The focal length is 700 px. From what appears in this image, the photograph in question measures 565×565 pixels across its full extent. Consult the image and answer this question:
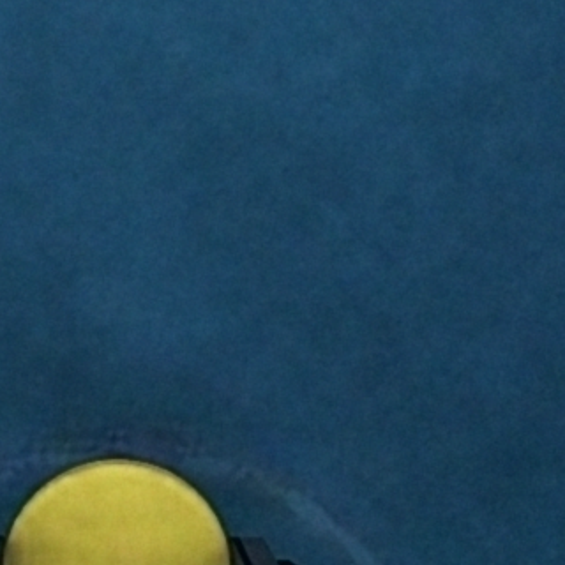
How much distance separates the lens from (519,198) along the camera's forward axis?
25.4 centimetres

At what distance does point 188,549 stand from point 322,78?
0.510 ft

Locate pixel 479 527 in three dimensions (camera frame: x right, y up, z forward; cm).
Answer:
(6.5, -8.4, 25.3)

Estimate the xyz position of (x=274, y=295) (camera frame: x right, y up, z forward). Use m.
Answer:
(-0.004, -0.005, 0.234)

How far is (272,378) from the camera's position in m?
0.234

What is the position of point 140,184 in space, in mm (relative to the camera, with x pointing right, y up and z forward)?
(-46, 31, 222)

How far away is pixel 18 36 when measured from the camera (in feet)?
0.697

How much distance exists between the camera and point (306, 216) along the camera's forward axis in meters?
0.236

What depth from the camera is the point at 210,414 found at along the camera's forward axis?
0.229 metres

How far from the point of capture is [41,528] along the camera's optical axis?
13.5 cm

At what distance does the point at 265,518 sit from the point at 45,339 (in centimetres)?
9.5

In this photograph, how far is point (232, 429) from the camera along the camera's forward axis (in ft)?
0.758

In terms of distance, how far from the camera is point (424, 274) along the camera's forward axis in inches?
9.69

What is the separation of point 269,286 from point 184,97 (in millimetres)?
66

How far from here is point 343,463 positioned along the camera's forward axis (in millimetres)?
241
